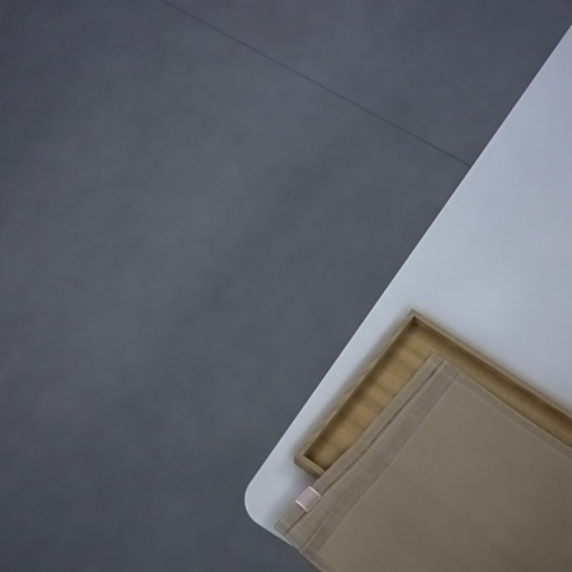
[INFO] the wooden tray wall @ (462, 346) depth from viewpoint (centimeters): 184
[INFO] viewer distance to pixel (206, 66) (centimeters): 307
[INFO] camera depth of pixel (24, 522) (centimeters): 261
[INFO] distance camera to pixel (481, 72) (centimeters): 304
